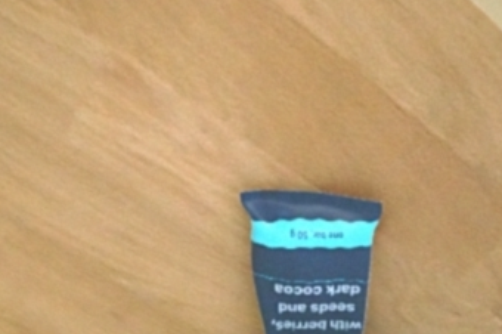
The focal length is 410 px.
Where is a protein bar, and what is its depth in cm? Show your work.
Location: (297, 309)
Opposite edges: (254, 285), (369, 285)
Apparent size = 369 - 254 = 115 px
Actual size ≈ 5.5 cm
Depth = focal length * actual size / apparent size = 410 * 5.5 / 115 = 19.6 cm
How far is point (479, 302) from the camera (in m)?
0.216
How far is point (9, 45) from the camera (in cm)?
16.4
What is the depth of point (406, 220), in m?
0.196
